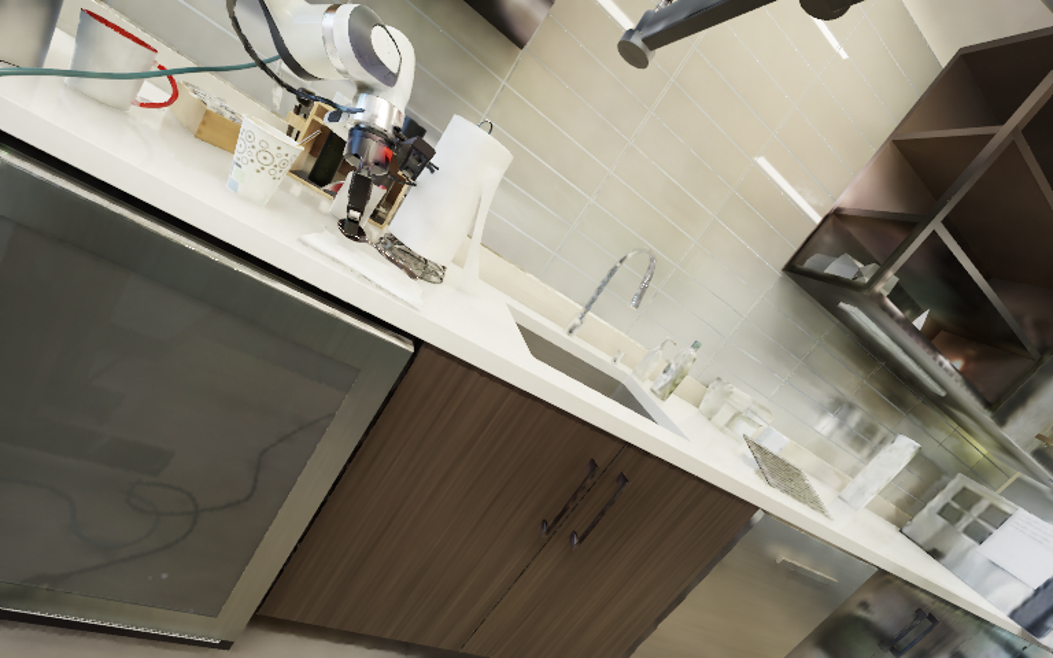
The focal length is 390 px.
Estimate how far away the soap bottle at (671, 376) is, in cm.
125.4
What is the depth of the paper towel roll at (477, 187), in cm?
80.6
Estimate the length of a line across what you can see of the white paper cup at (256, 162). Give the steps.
True span ≈ 13.5 cm
Edges: (238, 196), (275, 128)
Span in pixels = √((275 − 238)² + (196 − 128)²) = 77 px
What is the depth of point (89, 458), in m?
0.60
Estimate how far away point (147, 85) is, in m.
0.91
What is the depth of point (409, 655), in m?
1.04
